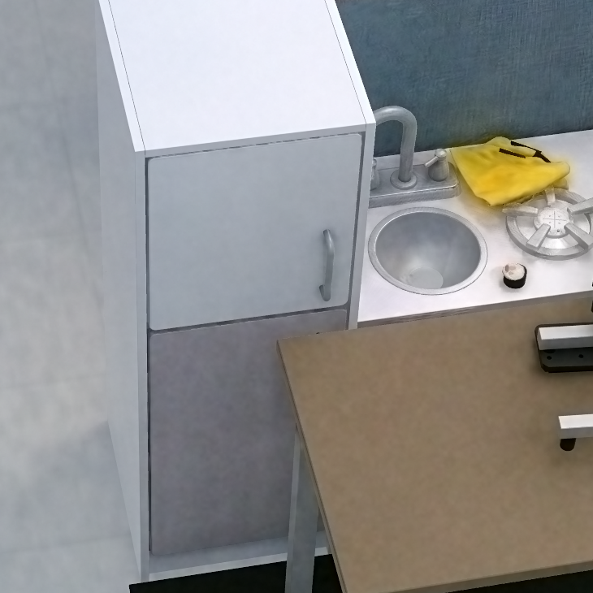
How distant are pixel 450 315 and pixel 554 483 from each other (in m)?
0.389

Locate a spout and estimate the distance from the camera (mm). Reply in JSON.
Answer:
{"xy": [387, 115], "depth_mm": 3043}

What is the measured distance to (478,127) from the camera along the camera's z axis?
3221 millimetres

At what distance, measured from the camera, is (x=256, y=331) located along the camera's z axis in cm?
296.2

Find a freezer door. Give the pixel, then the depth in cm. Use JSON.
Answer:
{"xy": [253, 221], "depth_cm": 280.8}

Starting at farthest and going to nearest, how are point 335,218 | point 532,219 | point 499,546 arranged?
point 532,219
point 335,218
point 499,546

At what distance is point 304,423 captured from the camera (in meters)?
2.767

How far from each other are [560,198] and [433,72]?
9.86 inches

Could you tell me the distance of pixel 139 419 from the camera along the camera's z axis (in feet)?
9.992

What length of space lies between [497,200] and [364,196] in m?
0.364

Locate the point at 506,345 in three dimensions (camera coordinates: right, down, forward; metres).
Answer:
(0.262, 0.061, 2.864)

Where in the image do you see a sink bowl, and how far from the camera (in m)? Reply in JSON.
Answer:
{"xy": [398, 245], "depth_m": 3.155}

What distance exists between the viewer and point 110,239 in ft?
10.159

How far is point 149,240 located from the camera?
9.167 ft

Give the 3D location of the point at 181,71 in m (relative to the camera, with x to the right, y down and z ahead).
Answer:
(-0.138, -0.272, 2.772)

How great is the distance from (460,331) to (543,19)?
48.6cm

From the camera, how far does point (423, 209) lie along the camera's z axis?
3152mm

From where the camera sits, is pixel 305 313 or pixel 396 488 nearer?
pixel 396 488

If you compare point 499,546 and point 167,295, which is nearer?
point 499,546

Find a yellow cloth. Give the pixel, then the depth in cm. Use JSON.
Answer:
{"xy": [500, 171], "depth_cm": 315.9}

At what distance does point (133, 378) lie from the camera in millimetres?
3038
